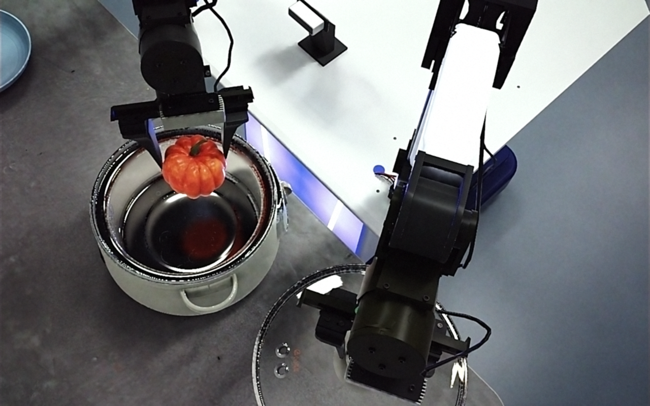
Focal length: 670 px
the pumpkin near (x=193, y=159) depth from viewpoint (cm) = 84
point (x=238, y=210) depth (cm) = 97
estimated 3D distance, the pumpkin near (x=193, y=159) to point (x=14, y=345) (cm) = 36
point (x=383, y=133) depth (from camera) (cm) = 110
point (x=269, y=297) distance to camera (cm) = 96
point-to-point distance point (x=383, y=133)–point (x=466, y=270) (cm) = 84
